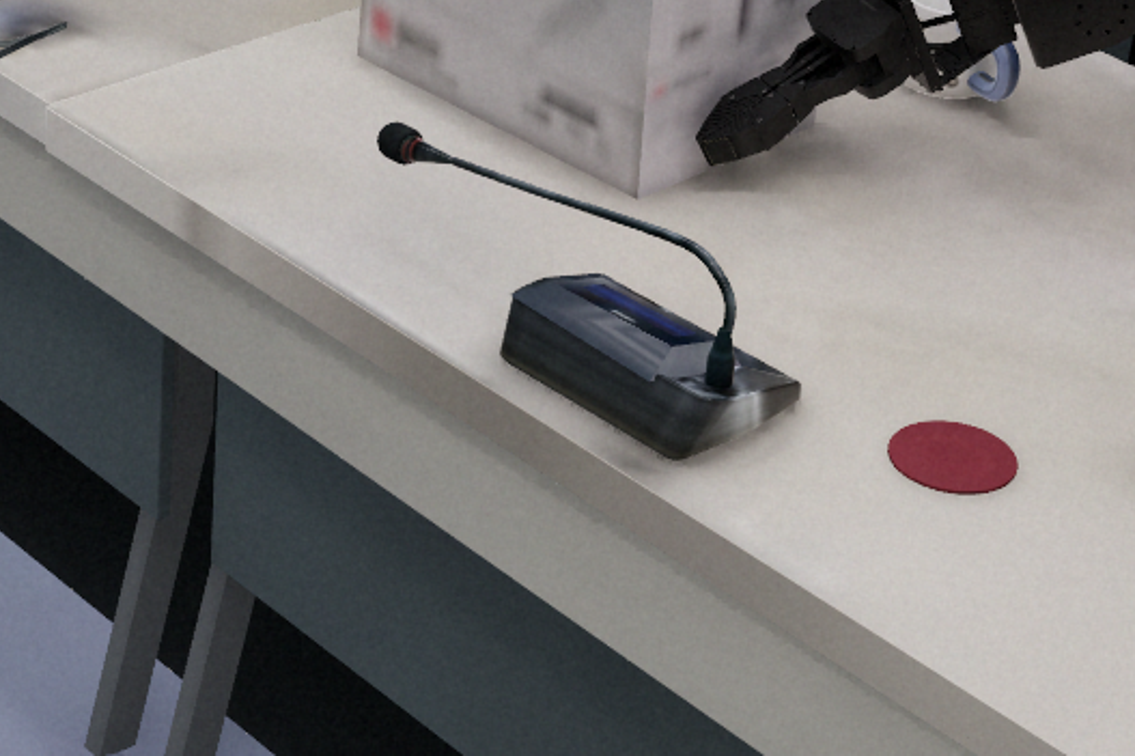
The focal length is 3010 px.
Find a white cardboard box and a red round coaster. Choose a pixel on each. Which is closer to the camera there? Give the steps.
White cardboard box: pixel (703, 14), depth: about 235.5 cm
Red round coaster: pixel (935, 457), depth: about 208.5 cm
Depths: 208.5 < 235.5
Closer: red round coaster
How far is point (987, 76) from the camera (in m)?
2.590
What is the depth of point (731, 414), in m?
2.056
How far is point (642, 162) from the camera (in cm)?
237.4
